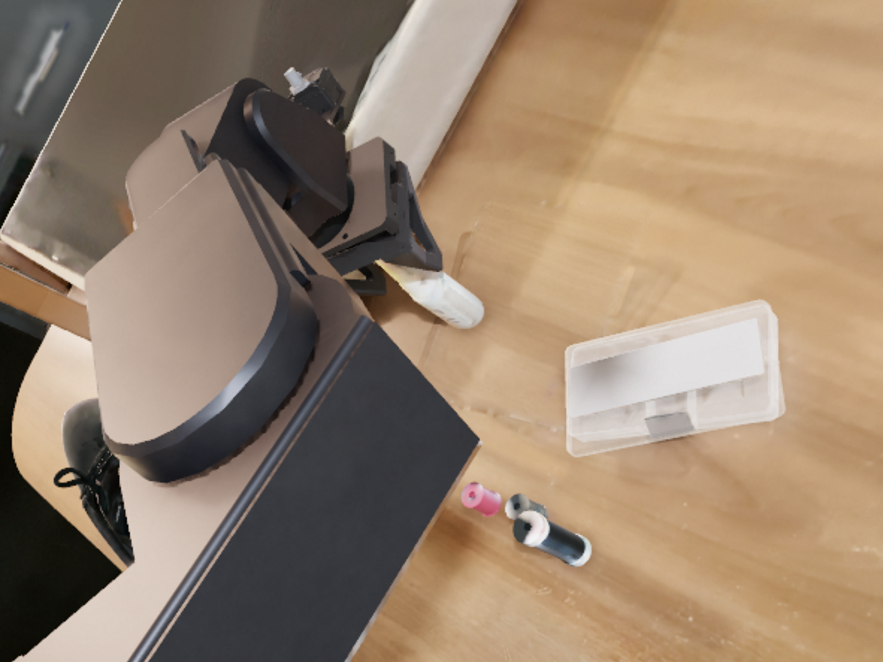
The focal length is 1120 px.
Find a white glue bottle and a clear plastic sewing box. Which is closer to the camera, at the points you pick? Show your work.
White glue bottle: pixel (459, 301), depth ≈ 78.6 cm
Clear plastic sewing box: pixel (670, 393), depth ≈ 67.1 cm
Comparison: 67.1 < 78.6
Closer to the camera: clear plastic sewing box
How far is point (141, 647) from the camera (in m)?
0.31
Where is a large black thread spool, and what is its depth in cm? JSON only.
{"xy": [546, 535], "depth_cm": 65.9}
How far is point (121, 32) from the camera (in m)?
1.10
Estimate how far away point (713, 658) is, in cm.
63.1
